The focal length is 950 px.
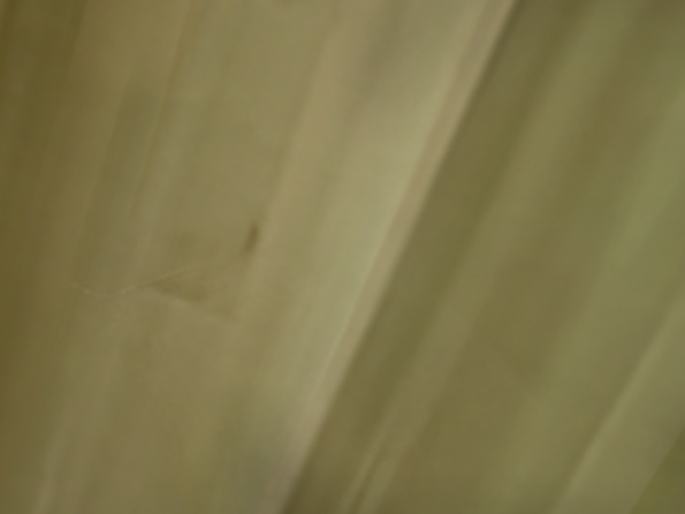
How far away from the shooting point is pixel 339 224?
207mm

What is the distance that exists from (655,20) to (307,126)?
72 millimetres

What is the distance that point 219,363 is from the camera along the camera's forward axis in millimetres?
225

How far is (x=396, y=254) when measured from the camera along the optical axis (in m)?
0.205

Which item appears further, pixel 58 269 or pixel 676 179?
pixel 58 269

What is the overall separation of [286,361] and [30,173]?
7.3cm

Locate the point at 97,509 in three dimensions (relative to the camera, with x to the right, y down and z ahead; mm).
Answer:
(-63, 65, 248)

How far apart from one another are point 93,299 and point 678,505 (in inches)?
5.58

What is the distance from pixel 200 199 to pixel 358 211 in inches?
1.42

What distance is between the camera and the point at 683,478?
0.205 meters

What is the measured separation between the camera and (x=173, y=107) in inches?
8.20

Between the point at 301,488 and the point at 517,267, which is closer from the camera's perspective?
the point at 517,267

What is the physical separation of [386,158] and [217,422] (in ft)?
0.257

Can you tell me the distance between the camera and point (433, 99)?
193 millimetres

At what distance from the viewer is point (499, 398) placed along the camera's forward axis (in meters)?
0.210

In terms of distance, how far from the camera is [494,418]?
212mm

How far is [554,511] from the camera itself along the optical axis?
21.5cm

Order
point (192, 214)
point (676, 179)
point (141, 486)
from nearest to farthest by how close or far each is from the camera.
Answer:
point (676, 179)
point (192, 214)
point (141, 486)

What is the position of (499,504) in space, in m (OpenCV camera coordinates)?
(0.036, 0.057, 0.218)

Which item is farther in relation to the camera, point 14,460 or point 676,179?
point 14,460

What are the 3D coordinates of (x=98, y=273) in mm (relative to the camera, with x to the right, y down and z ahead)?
(-57, 4, 226)

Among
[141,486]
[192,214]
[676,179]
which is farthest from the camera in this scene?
[141,486]

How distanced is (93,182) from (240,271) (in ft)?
0.127
